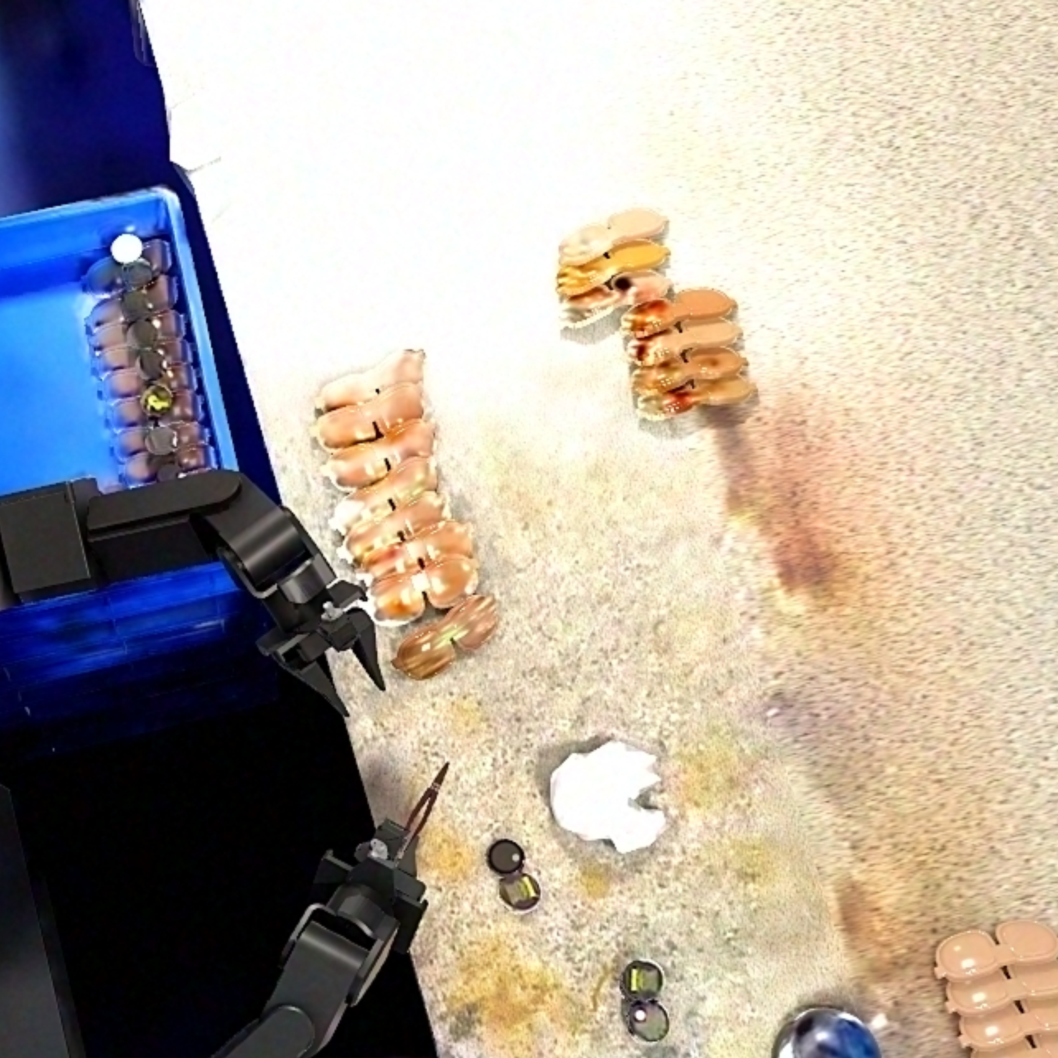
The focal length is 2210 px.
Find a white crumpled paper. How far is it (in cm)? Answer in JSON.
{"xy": [607, 777], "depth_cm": 211.7}
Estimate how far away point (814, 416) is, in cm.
229.7
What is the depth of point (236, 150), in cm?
241.2
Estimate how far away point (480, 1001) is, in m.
2.087
